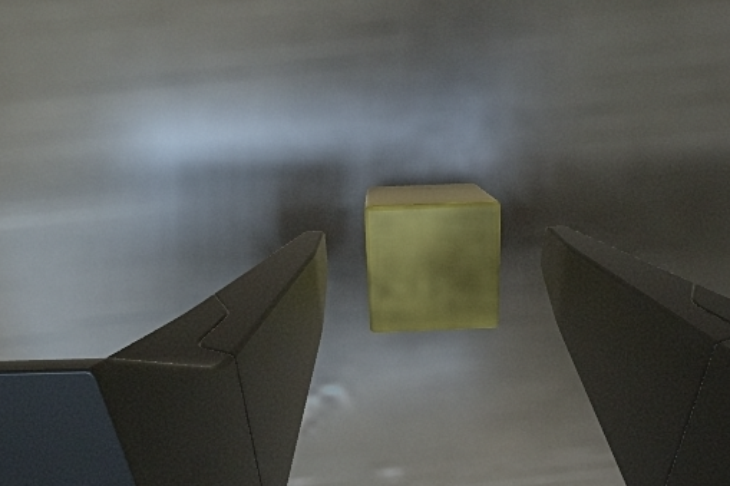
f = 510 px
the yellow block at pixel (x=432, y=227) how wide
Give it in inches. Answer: 1.1 inches
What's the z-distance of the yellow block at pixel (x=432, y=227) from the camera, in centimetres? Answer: 10.1 centimetres
